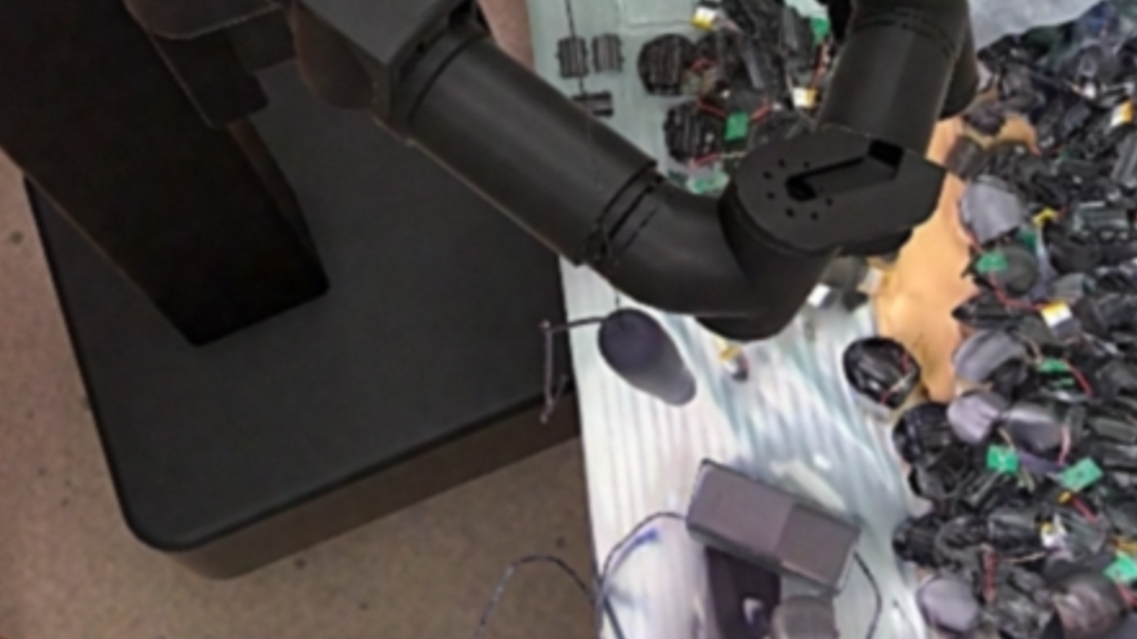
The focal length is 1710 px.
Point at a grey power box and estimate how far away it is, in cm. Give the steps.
Position in the image: (800, 547)
Opposite edges: (691, 495), (853, 562)
Size in the image = sqrt((853 - 691)^2 + (562 - 495)^2) = 175 px
Physical size: about 13.1 cm
Depth = focal length * physical size / size in the image = 1710 * 13.1 / 175 = 128.0 cm
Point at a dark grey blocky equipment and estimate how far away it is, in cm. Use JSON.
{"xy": [808, 617], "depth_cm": 127.7}
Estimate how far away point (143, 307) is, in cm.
204.4
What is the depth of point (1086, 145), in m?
1.419
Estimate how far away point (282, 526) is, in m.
1.973
